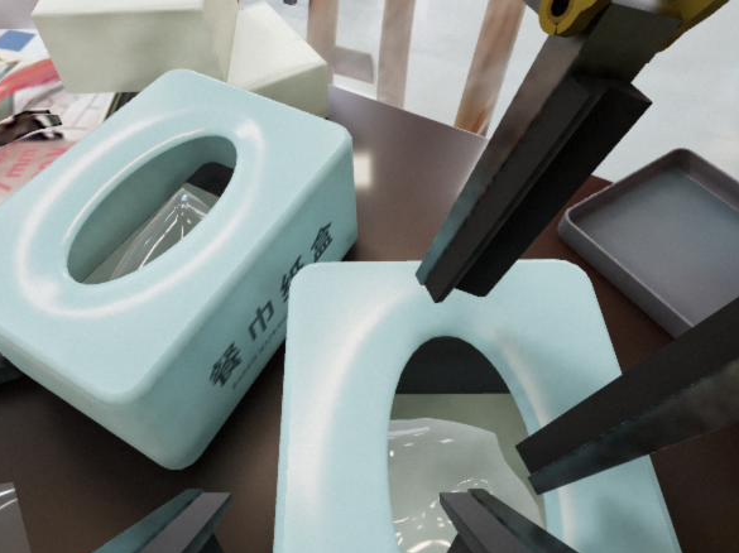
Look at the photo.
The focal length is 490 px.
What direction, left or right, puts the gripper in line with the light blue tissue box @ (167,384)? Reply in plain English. From what I can see, left.
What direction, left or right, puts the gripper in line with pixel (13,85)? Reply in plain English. From what I can see, left.
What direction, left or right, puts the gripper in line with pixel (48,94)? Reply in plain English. From what I can see, left.
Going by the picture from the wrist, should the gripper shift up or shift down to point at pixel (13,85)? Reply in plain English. Up in the wrist-cam view.
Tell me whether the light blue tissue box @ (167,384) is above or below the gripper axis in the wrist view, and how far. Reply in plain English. About 37 mm up.
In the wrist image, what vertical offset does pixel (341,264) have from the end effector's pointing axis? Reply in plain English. About 80 mm up.
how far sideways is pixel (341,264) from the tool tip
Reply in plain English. Roughly 2 mm right for pixel (341,264).
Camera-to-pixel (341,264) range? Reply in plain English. 179 mm from the camera.
